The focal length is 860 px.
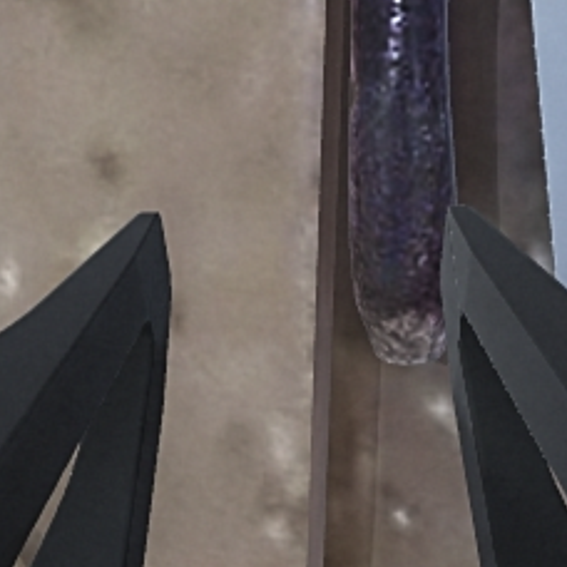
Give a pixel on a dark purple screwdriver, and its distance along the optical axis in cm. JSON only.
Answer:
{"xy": [416, 200], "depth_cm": 18.2}

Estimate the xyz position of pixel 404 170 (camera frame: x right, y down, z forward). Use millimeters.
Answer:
(26, -24, 180)

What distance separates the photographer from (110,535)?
100mm

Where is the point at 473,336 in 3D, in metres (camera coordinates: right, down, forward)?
(0.024, 0.006, 0.108)

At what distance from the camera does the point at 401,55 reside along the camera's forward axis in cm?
17.4

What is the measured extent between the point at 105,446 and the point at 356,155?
0.331ft

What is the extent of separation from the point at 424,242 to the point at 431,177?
14 mm

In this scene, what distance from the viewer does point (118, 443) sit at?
10.4cm

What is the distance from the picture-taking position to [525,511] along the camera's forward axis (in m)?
0.10

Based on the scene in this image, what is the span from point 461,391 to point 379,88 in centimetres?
8.7

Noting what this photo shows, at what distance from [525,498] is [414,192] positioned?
0.303ft

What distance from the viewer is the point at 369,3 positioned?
0.17 metres

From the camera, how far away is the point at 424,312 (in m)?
0.19

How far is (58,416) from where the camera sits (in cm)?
7.4

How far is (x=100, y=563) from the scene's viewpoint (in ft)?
0.33
